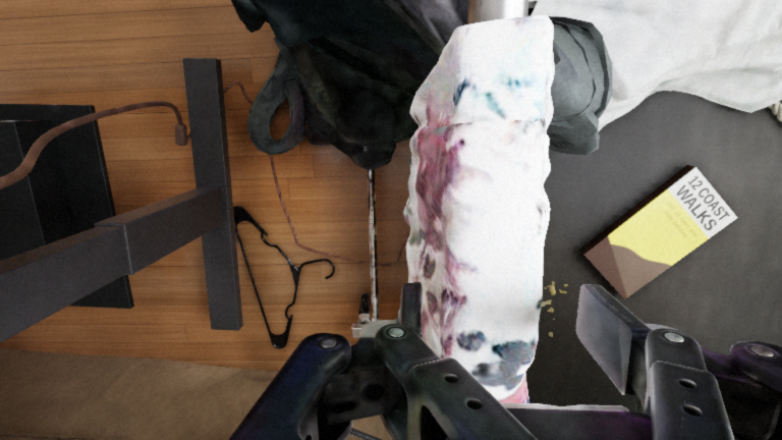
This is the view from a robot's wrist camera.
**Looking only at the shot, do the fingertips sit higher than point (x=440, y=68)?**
no

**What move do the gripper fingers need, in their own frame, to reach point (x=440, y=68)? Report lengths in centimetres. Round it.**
left: 2 cm; up: 9 cm; forward: 2 cm

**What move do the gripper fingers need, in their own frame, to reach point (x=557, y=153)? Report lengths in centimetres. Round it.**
right: 16 cm; up: 2 cm; forward: 41 cm

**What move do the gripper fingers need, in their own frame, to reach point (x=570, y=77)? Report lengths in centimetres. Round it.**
right: 7 cm; up: 9 cm; forward: 15 cm

